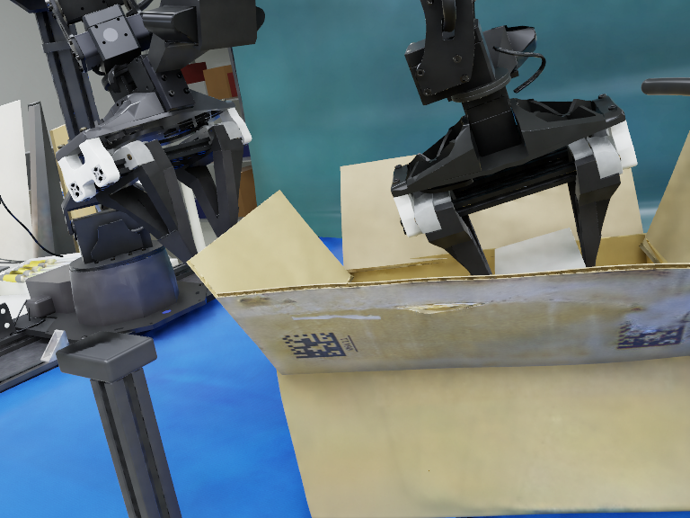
Which is closest to the camera between point (217,307) and point (237,309)?

point (237,309)

Of point (16,307) and point (420,314), is the latter farther from the camera? Yes or no?

no

Need to know if point (498,137) is further from the camera than point (531,196). Yes or no?

no

Give the depth of point (130,136) relative to the camera. No need to be exact.

0.49 meters

